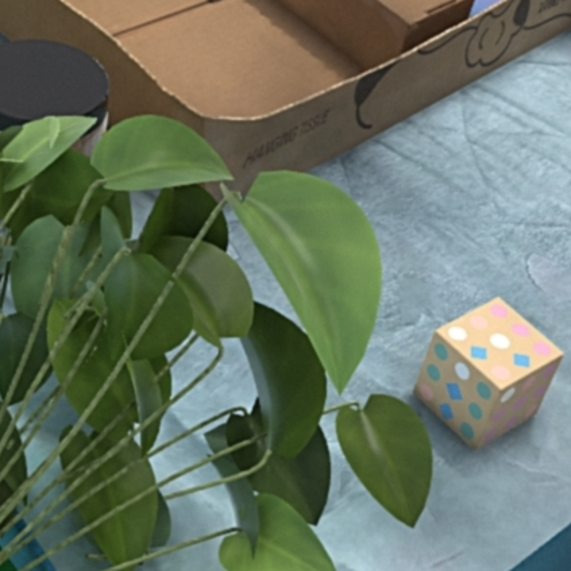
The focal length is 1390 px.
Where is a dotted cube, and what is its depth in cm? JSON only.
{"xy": [478, 348], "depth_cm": 81.3}
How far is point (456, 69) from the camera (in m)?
1.048
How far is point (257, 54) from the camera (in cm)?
105.8
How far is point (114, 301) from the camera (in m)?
0.629
